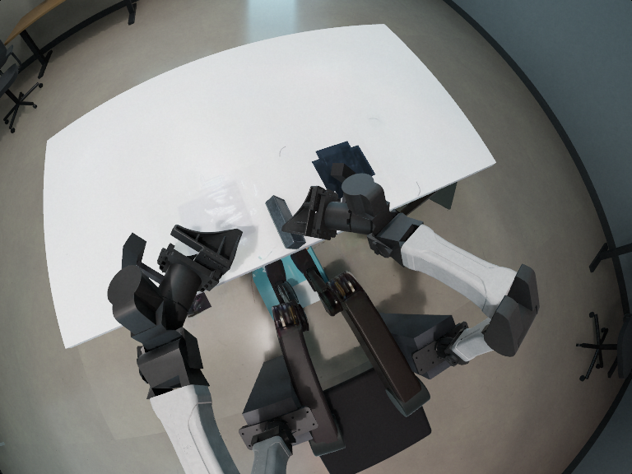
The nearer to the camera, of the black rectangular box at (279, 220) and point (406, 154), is the black rectangular box at (279, 220).
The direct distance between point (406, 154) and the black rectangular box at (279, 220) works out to 43.1 centimetres.
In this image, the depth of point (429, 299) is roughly 141.8 centimetres.
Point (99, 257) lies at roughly 57.5 centimetres from the camera.
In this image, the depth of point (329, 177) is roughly 69.6 centimetres.
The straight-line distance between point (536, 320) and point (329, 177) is 189.7 centimetres.
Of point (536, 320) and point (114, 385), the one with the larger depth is point (536, 320).
